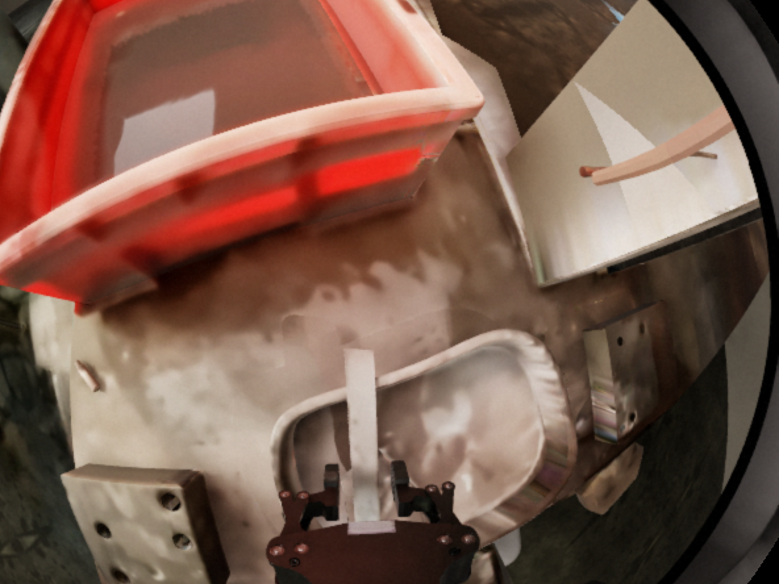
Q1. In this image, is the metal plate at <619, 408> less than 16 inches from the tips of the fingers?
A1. yes

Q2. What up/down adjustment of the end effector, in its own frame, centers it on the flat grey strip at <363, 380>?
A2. 2.1 inches up

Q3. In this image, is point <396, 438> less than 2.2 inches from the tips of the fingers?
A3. yes

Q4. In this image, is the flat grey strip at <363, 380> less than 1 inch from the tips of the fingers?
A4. no

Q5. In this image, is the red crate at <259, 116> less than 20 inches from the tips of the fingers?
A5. yes

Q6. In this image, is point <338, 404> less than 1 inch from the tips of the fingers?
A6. no

